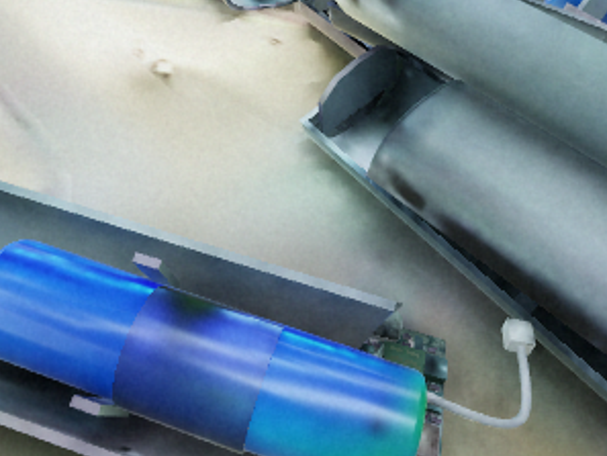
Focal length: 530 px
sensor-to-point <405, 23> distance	4.1 in
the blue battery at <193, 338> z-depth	2.7 in
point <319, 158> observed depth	5.3 in
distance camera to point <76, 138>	4.9 in
